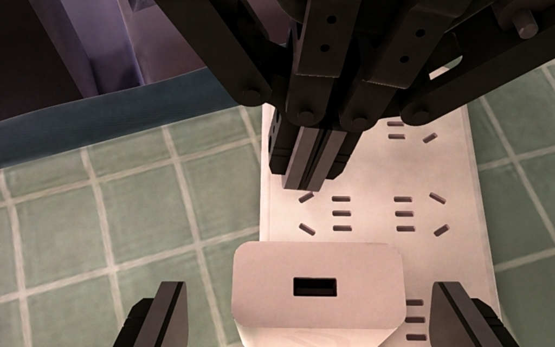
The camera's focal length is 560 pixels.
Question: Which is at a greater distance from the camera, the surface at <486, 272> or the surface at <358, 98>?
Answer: the surface at <486, 272>

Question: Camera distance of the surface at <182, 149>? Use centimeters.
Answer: ~27.2 cm

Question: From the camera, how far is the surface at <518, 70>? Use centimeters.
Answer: ~16.0 cm

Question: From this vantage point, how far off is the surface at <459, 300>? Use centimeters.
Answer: ~15.5 cm

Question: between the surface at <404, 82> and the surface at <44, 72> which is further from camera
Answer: the surface at <44, 72>

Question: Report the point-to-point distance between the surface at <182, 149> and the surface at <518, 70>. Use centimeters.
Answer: ~16.2 cm

